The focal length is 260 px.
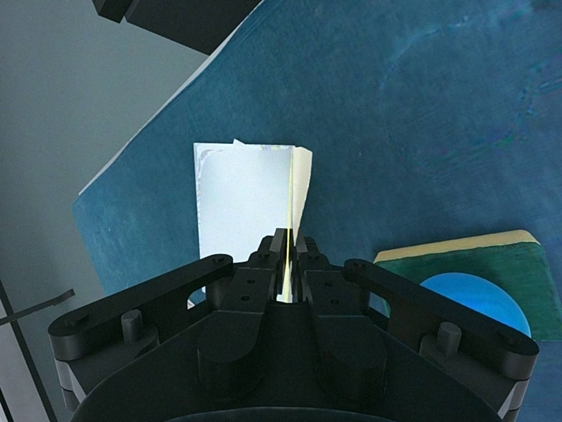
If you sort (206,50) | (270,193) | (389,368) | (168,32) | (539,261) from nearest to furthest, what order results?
1. (389,368)
2. (539,261)
3. (270,193)
4. (168,32)
5. (206,50)

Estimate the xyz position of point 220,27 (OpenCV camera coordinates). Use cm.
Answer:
(-10.2, -30.9, 43.8)

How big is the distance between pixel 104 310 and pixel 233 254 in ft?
0.850

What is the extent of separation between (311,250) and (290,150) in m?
0.150

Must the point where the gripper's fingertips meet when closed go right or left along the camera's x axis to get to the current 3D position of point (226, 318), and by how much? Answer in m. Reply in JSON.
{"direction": "left", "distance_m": 0.017}

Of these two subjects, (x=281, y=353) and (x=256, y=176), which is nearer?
(x=281, y=353)

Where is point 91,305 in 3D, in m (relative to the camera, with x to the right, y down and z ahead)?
(-0.055, 0.027, 0.075)

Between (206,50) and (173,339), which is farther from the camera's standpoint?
(206,50)

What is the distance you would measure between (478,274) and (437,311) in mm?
140

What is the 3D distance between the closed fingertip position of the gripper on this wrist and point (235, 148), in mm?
179

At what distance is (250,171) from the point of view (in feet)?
0.946

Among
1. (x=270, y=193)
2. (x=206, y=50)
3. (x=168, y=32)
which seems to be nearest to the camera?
(x=270, y=193)

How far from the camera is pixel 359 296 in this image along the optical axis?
0.335 ft

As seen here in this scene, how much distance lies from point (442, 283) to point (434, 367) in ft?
0.400

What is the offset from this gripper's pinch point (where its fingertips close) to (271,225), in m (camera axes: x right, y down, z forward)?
(-0.015, -0.006, 0.138)

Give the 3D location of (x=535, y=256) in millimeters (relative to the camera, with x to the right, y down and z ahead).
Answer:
(160, 29, 163)

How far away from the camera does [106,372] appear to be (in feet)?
0.205

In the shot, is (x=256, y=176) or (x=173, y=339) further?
(x=256, y=176)

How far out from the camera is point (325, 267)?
0.102 meters

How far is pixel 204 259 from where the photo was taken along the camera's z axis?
0.347 feet

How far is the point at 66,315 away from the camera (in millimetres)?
71

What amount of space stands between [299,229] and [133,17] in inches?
16.12

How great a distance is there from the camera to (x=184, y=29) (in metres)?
0.413

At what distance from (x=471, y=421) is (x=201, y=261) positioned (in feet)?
0.293

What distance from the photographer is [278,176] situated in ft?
0.885

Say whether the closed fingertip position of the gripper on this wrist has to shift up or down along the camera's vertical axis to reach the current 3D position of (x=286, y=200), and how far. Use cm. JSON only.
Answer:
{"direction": "up", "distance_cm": 3.2}

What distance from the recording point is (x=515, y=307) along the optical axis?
14.5 cm
